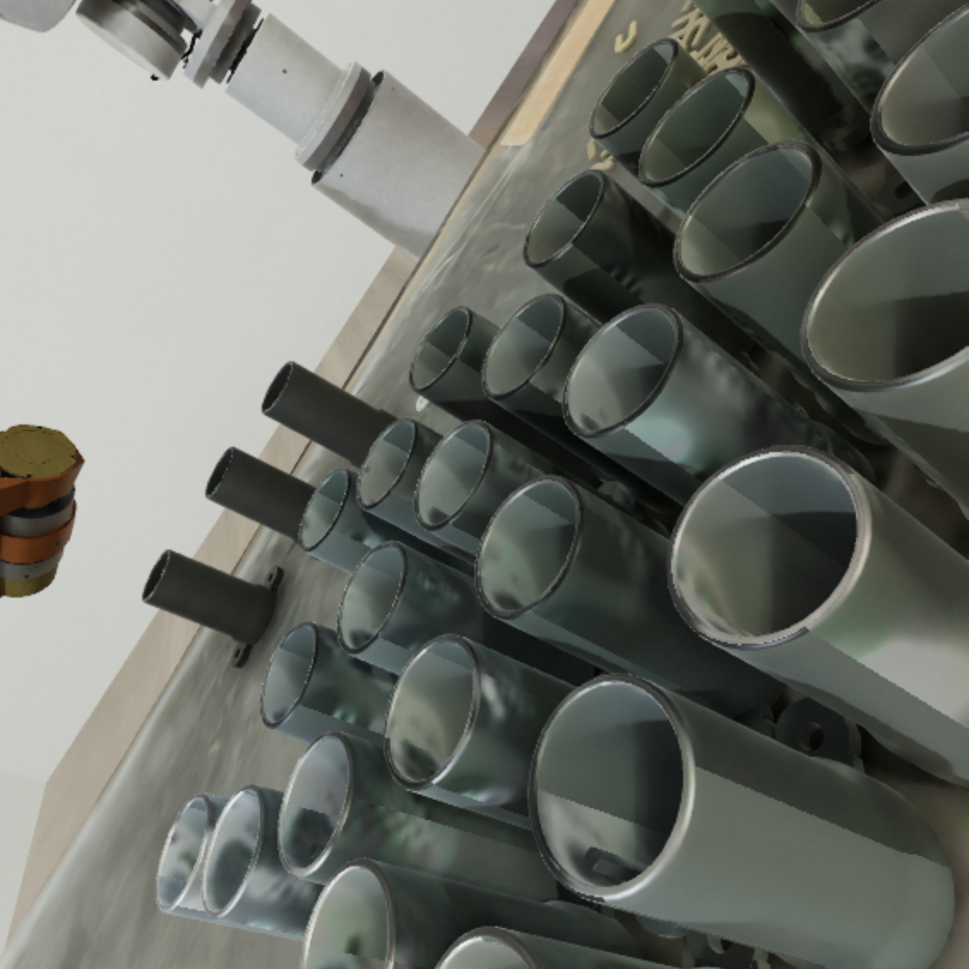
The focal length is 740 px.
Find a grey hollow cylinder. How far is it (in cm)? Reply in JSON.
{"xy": [834, 567], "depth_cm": 8.9}
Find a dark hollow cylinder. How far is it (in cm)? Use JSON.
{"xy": [213, 596], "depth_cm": 27.7}
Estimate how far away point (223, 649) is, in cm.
31.7
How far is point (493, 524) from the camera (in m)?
0.110
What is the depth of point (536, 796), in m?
0.080
